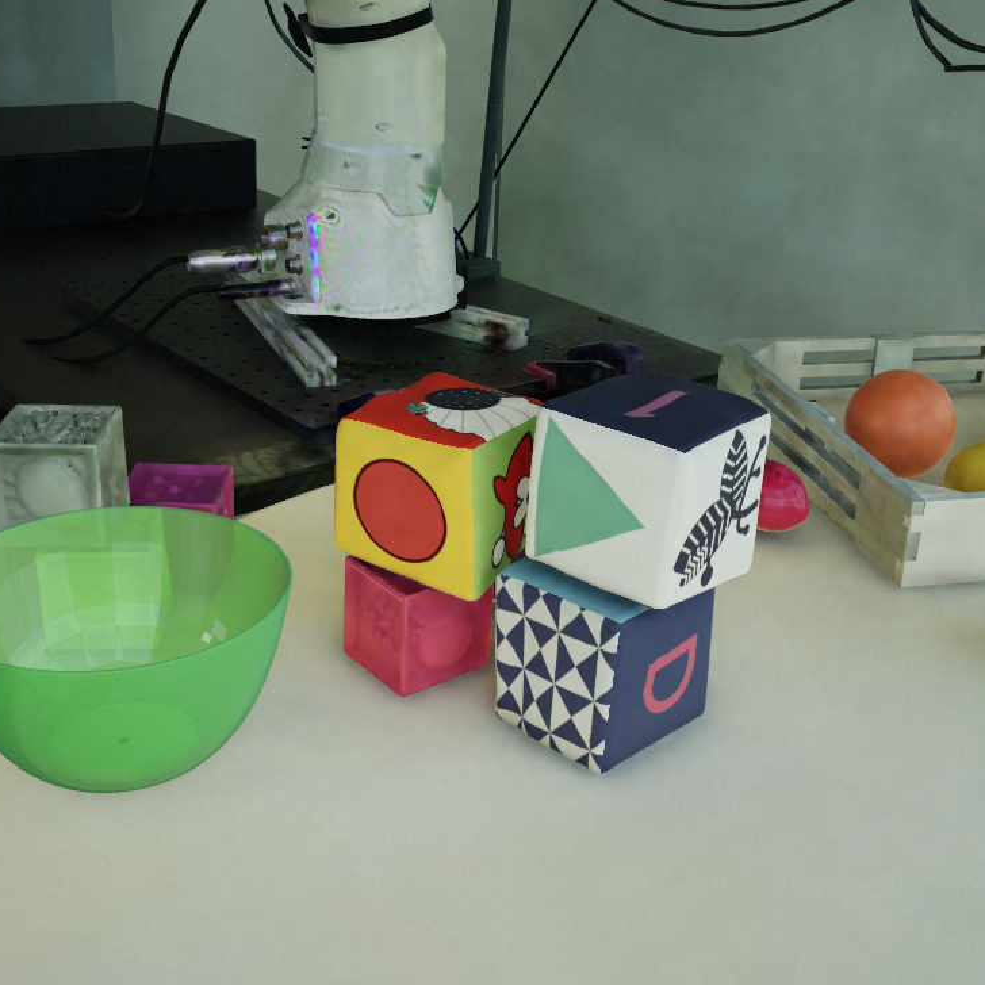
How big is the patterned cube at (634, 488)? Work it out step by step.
Real span ~ 10.3 cm
Opposite edges: (530, 474), (759, 505)
Span in pixels = sqrt((759 - 530)**2 + (505 - 474)**2) = 231 px
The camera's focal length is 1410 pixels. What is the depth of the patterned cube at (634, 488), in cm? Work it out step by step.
Depth = focal length * real span / span in pixels = 1410 * 10.3 / 231 = 62.9 cm
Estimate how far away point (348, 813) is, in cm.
60.0
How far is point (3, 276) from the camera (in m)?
1.456
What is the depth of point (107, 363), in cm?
121.6
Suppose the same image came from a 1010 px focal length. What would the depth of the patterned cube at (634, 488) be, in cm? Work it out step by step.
Depth = focal length * real span / span in pixels = 1010 * 10.3 / 231 = 45.0 cm
